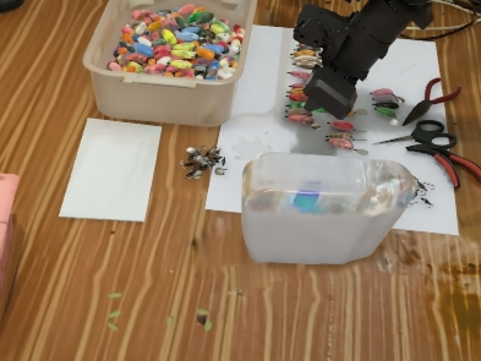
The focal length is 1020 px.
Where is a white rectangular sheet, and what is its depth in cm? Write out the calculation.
Pixel: (93, 191)
Endpoints: (73, 165), (152, 179)
Apparent span = √((152 − 73)² + (179 − 165)²) = 80 px
Physical span ≈ 10.4 cm
Distance = focal length × physical span ÷ apparent span = 1020 × 10.4 ÷ 80 = 132.6 cm
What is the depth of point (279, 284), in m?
1.149
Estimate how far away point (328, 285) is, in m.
1.154
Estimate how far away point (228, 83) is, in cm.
134.5
